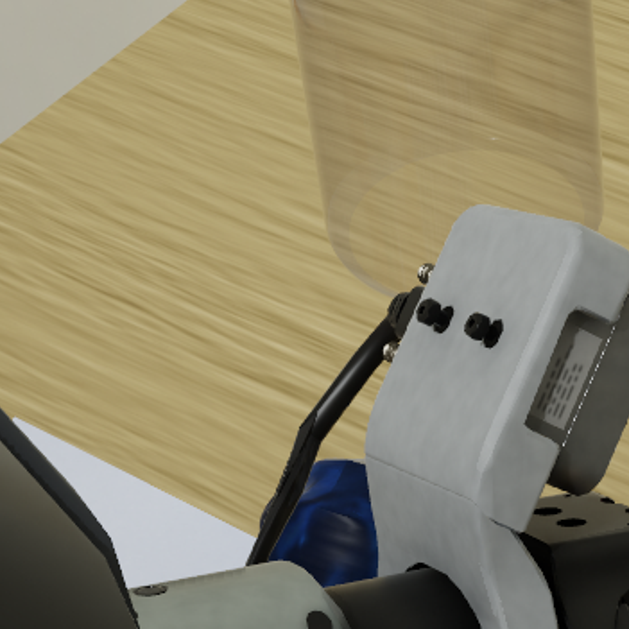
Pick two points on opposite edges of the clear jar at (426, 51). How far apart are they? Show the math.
Physical size: about 10.1 cm
Edges: (301, 74), (592, 22)
Apparent size = sqrt((592 - 301)^2 + (74 - 22)^2) = 296 px
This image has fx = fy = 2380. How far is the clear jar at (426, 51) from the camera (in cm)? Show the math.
Depth = focal length * physical size / apparent size = 2380 * 10.1 / 296 = 81.2 cm
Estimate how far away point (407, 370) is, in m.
0.458
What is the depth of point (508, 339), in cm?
43.3
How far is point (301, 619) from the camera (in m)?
0.419
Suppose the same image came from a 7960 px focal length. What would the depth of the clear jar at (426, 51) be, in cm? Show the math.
Depth = focal length * physical size / apparent size = 7960 * 10.1 / 296 = 271.6 cm
